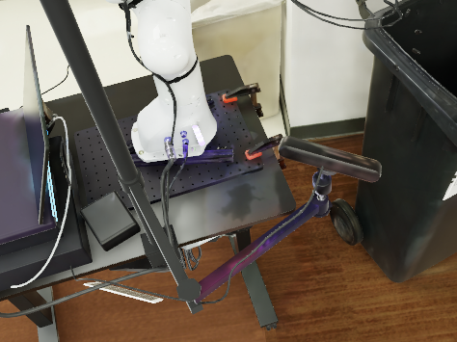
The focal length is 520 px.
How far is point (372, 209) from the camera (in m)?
1.887
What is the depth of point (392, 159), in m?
1.592
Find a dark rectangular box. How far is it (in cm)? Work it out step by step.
Location: (110, 223)
Edge pixels: (97, 199), (123, 241)
Size in the image = √((123 − 97)² + (241 − 199)²) = 49 px
Real size ≈ 11.9 cm
Depth = focal length × real size ÷ size in the image = 520 × 11.9 ÷ 49 = 126.3 cm
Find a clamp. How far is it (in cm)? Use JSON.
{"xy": [229, 97], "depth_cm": 147.2}
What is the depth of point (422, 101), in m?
1.246
